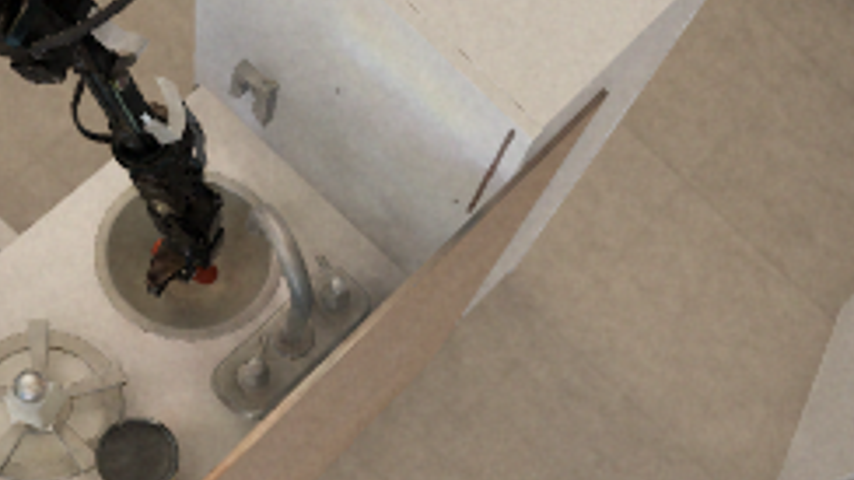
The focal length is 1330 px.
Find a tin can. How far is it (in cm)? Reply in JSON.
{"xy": [134, 467], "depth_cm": 107.2}
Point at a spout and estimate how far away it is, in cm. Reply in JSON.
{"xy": [288, 257], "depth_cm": 104.5}
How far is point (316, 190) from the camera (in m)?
1.24
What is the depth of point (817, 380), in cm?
187.6
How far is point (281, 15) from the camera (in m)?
1.02
